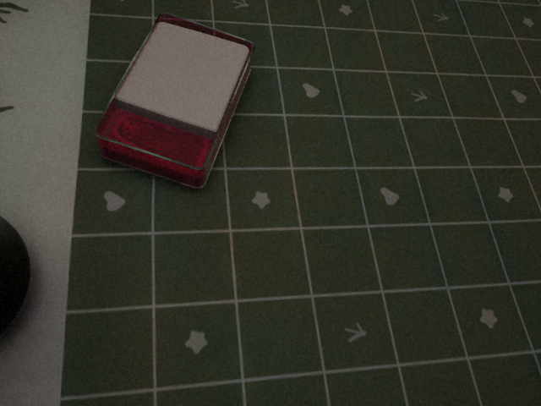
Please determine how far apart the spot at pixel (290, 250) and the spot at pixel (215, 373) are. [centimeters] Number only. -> 9.3
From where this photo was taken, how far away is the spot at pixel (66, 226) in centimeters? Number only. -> 30.0
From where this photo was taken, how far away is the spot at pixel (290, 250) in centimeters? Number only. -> 32.0
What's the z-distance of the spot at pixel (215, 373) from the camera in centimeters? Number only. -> 27.6
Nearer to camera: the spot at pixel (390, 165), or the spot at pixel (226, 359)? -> spot at pixel (226, 359)
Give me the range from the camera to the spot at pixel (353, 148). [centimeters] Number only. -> 36.8
